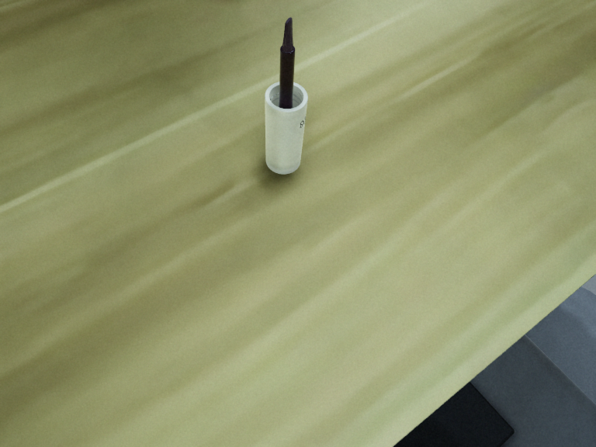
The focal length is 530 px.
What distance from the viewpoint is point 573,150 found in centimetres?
25.7

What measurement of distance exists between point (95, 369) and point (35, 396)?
21 millimetres

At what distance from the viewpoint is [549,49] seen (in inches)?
11.64

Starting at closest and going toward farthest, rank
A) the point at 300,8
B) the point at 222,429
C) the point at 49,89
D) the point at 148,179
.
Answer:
the point at 222,429 < the point at 148,179 < the point at 49,89 < the point at 300,8

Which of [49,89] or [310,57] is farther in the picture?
[310,57]

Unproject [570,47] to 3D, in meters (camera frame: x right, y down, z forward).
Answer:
(0.151, -0.098, 0.297)

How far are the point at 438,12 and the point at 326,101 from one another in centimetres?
10.0

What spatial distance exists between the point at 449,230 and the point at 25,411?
0.575ft

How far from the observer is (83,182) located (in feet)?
0.761

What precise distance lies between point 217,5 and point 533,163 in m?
0.188

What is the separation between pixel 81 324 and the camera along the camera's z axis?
198 mm

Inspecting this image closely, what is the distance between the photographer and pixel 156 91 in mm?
263

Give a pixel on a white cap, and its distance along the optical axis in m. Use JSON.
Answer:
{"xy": [287, 137], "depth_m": 0.218}

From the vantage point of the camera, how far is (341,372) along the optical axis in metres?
0.194

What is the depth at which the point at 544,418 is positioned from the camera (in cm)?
72.9

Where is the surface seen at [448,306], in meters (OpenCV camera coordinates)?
(0.059, 0.033, 0.210)

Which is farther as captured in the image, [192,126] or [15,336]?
[192,126]

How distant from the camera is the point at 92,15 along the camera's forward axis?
0.289m
